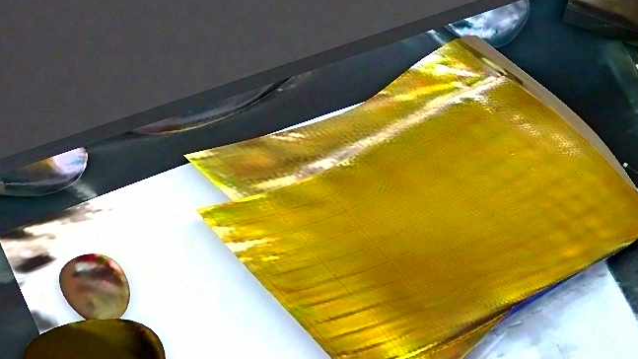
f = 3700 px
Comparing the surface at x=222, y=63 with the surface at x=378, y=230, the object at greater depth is the surface at x=378, y=230.
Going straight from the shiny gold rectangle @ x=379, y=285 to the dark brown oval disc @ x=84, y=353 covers 35 cm.
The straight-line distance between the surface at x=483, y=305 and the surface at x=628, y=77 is 41 cm.
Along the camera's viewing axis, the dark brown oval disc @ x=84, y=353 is 424 cm out.
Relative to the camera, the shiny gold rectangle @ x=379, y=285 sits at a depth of 429 cm.
